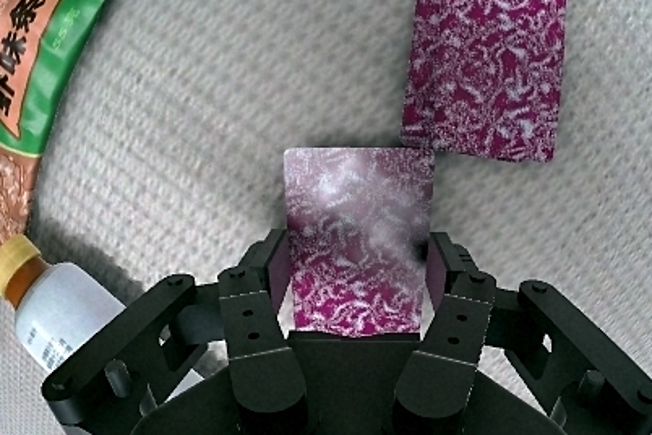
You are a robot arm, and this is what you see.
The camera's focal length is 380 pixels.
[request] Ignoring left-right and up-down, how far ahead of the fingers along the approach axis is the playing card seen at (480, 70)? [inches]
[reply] 0.7
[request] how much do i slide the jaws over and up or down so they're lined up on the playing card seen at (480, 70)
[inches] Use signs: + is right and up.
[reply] [1.9, 2.9]
